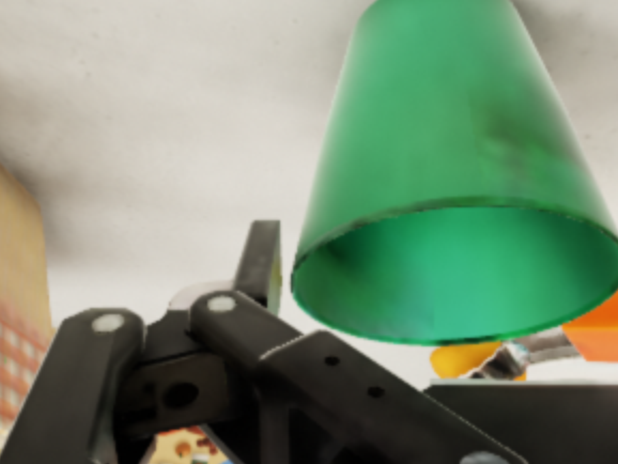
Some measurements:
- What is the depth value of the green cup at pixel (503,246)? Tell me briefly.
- Depth: 19.2 cm.
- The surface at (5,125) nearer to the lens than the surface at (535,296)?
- No
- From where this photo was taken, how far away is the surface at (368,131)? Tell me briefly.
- Close to 14.6 cm.
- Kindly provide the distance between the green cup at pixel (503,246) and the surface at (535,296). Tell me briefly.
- Approximately 1.8 cm.
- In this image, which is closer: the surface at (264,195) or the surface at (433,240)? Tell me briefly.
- Looks like the surface at (433,240).
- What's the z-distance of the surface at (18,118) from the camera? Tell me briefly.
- Approximately 23.4 cm.
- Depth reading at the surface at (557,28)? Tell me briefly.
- 18.8 cm.
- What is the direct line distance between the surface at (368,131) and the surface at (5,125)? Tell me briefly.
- Roughly 15.1 cm.
